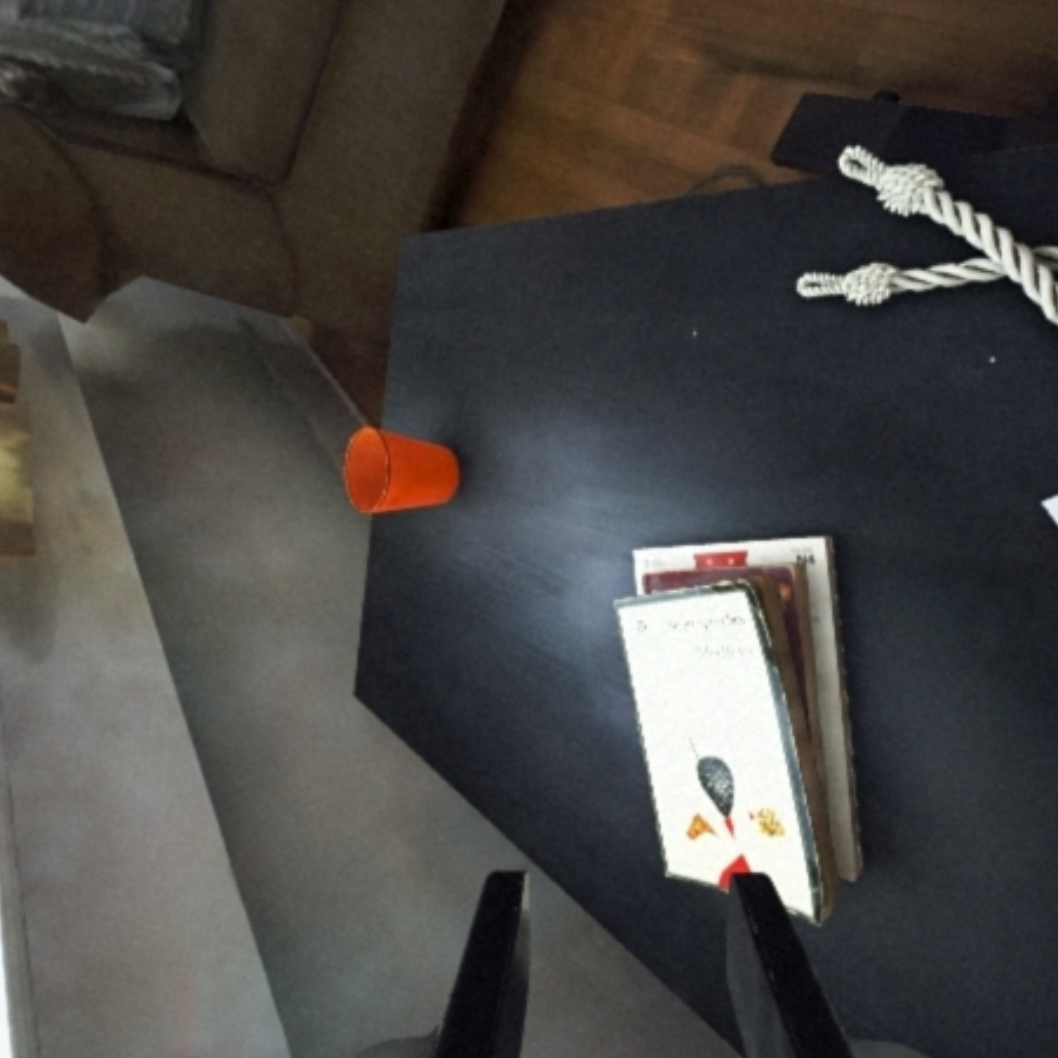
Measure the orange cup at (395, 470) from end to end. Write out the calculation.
Real size ≈ 10.4 cm
Edge pixels: (346, 470), (458, 470)
Apparent size = 458 - 346 = 112 px
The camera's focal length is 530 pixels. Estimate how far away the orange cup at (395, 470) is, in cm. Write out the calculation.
Distance = focal length * real size / apparent size = 530 * 10.4 / 112 = 49.2 cm
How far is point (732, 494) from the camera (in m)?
0.348
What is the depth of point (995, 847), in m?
0.266
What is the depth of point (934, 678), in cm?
28.0
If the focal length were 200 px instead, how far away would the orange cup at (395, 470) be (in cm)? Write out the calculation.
Distance = focal length * real size / apparent size = 200 * 10.4 / 112 = 18.6 cm
